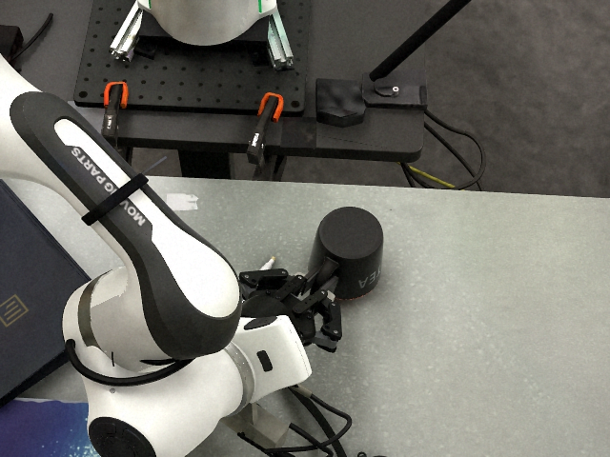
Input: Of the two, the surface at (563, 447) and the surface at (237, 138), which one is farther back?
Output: surface at (237, 138)
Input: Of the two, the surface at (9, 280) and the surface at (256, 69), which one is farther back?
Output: surface at (256, 69)
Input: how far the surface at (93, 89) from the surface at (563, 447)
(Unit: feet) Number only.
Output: 2.4
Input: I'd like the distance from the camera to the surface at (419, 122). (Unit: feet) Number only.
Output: 4.1
